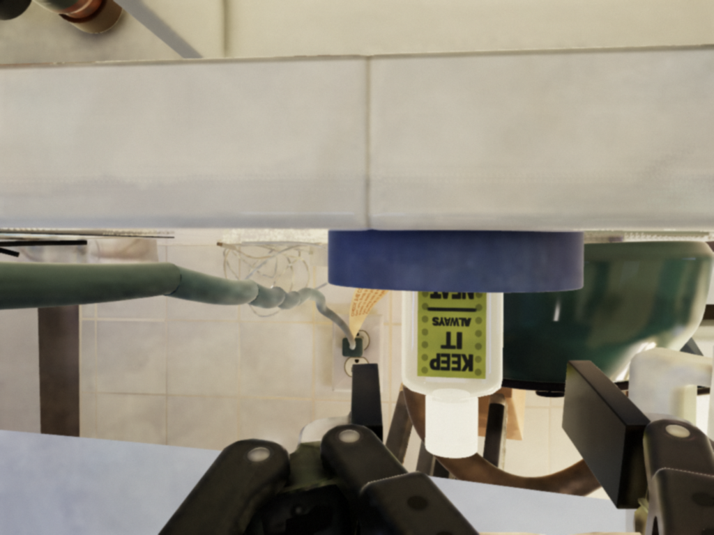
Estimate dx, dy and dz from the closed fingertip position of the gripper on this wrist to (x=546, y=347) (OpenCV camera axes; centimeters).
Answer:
(9.6, 1.9, 22.5)

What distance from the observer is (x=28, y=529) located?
52.8 centimetres

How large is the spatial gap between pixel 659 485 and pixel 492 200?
0.108m

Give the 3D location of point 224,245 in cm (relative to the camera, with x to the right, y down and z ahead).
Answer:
(-14.4, -2.4, 63.1)

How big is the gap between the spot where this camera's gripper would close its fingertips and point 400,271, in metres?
0.051

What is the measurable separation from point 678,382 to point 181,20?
330mm

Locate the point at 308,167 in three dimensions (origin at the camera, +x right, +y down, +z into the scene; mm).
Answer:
(-16, -34, 196)

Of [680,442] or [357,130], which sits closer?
[680,442]

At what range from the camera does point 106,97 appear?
0.203 meters

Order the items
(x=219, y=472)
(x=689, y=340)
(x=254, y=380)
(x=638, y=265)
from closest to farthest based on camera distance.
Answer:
(x=219, y=472) → (x=638, y=265) → (x=689, y=340) → (x=254, y=380)

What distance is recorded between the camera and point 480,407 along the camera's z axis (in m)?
0.605

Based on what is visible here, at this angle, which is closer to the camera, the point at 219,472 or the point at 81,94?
the point at 219,472

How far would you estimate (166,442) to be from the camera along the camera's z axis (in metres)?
0.866

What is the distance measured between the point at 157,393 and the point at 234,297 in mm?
772

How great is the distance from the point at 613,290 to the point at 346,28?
0.241 m

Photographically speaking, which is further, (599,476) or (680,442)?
(599,476)

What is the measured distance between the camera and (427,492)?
0.315 feet

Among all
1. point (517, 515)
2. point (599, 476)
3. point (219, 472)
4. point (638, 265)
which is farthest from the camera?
point (517, 515)

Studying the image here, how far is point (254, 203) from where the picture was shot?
0.198 metres

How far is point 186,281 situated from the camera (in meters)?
0.135

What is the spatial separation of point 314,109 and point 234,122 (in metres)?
0.028

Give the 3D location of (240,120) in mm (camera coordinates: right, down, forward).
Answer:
(-40, -50, 198)

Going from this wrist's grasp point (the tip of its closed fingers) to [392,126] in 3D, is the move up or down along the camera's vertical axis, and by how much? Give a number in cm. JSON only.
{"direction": "up", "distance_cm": 8.2}

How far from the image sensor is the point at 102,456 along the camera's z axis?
0.510m

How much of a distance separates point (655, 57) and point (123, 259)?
395mm

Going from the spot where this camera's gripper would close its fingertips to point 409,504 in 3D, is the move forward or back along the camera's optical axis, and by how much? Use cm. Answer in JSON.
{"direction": "back", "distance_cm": 7.9}

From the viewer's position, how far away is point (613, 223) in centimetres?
18.7
